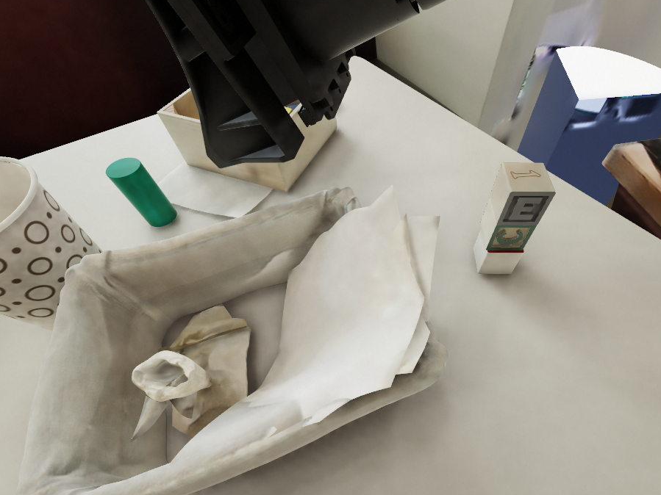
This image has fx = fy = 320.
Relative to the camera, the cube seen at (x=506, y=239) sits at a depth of 23.2 centimetres.
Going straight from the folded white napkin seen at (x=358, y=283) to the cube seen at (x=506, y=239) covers 13.6 centimetres.
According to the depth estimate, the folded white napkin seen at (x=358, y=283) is 17.7 centimetres from the camera.
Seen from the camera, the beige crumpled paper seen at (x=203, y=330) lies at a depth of 22.7 centimetres.
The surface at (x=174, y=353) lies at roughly 18.1 centimetres from the camera.
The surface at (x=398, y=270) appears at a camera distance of 16.2 centimetres.
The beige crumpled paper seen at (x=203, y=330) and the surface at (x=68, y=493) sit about 10.7 centimetres from each other.
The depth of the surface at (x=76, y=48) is 83.8 centimetres.
